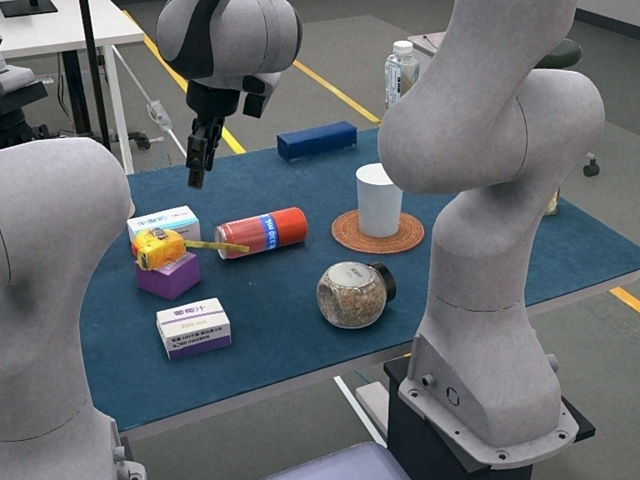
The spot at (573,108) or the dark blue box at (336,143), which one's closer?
The spot at (573,108) is closer to the camera.
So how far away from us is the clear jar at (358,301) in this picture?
1.03 metres from the camera.
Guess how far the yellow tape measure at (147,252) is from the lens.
I'd say 1.09 metres.
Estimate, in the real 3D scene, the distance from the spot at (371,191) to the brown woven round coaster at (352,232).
Somewhere around 0.09 metres.
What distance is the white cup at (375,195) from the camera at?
Close to 1.23 metres.
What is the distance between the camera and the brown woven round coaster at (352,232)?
1.29 metres, roughly.
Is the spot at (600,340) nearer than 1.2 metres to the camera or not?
No.
